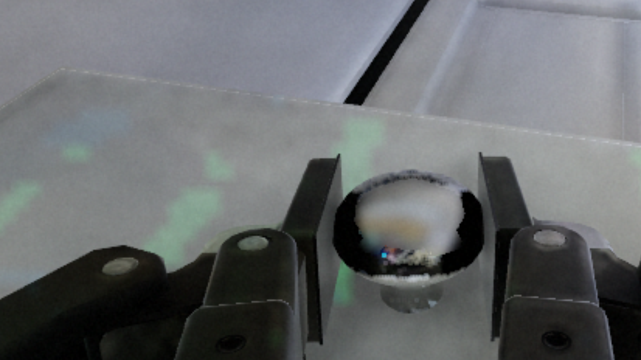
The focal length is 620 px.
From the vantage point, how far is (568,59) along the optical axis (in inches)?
23.50

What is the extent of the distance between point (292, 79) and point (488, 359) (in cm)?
48.2

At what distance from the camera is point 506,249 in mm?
100

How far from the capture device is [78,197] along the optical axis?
0.178 metres

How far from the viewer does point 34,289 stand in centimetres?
9.2

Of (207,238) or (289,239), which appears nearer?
(289,239)

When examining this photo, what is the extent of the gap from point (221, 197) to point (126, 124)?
0.051 m

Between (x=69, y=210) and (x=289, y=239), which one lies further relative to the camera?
(x=69, y=210)

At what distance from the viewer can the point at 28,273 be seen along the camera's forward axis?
0.158m

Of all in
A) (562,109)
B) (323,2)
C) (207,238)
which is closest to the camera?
(207,238)

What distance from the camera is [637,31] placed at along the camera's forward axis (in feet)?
2.104

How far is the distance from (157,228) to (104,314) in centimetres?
7.7

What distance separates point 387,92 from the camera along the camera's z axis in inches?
22.86

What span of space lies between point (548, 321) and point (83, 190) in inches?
5.67

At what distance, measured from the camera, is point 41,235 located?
0.168 m

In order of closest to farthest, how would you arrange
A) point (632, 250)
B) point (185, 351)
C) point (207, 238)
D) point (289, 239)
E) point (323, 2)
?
point (185, 351), point (289, 239), point (632, 250), point (207, 238), point (323, 2)

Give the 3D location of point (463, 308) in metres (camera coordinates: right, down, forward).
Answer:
(0.031, 0.027, 0.133)

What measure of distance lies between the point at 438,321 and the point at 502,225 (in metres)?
0.038

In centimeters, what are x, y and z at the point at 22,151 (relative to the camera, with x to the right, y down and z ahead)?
(-8.4, -0.9, 19.8)

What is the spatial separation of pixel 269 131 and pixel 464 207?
0.282 ft

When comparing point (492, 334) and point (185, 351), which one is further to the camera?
point (492, 334)

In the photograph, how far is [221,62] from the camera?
24.39 inches

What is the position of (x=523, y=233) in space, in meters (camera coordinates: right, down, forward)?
(0.031, 0.008, 0.092)
